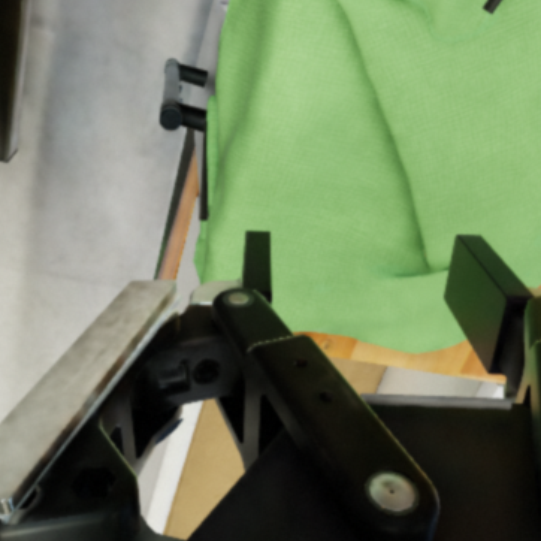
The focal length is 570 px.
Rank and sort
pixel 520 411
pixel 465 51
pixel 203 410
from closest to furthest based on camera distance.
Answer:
1. pixel 520 411
2. pixel 465 51
3. pixel 203 410

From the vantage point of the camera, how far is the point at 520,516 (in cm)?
7.9

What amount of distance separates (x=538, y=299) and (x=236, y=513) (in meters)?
0.083

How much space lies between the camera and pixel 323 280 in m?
0.257

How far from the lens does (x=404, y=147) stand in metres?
0.230

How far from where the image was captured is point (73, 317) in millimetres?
910

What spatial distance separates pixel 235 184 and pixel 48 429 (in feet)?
0.548

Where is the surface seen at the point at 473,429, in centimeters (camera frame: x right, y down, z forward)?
(3.2, 2.5, 9.4)

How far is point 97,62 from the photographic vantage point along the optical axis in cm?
73.0

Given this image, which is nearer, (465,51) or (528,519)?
(528,519)

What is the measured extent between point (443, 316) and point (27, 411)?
220mm

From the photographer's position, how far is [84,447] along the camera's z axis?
0.272ft

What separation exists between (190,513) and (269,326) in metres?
0.382

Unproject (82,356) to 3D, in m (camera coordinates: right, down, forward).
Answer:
(-0.032, 0.014, 0.096)

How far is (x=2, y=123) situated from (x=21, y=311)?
12.64 inches

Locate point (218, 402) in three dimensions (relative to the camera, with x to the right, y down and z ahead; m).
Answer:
(-0.012, 0.029, 0.128)

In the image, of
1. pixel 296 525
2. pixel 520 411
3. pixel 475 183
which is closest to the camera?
pixel 296 525

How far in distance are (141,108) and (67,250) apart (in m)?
0.247

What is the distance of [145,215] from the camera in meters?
0.844

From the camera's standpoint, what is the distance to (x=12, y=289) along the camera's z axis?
0.870m

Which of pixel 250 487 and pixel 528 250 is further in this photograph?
pixel 528 250

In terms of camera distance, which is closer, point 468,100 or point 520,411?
point 520,411

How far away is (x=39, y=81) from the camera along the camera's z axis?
73.1 centimetres
